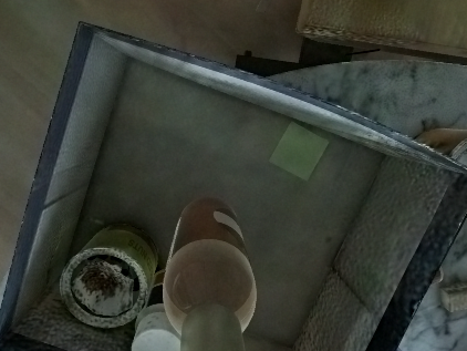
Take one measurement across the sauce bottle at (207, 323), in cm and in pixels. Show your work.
Actual span ≈ 3.6 cm
Edge pixels: (171, 325), (249, 321)
Span in pixels = sqrt((249 - 171)^2 + (325 - 321)^2) = 78 px
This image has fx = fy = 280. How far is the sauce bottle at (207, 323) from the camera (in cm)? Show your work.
Depth = focal length * actual span / span in pixels = 280 * 3.6 / 78 = 12.9 cm
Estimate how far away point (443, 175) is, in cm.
23.9
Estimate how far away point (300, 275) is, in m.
0.341
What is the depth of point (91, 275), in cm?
29.8
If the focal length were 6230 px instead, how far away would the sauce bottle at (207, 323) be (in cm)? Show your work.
Depth = focal length * actual span / span in pixels = 6230 * 3.6 / 78 = 287.5 cm
